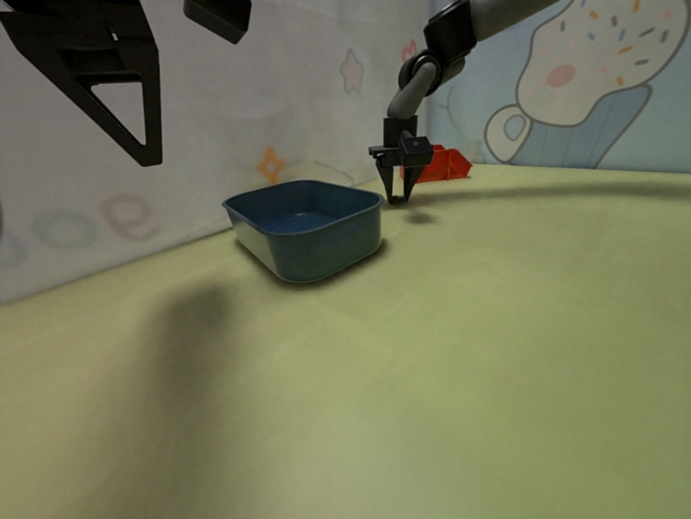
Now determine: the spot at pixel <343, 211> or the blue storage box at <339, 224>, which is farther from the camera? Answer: the spot at pixel <343, 211>
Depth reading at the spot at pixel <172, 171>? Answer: around 14.5 inches
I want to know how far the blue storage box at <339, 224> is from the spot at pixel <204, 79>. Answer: around 12.2 inches
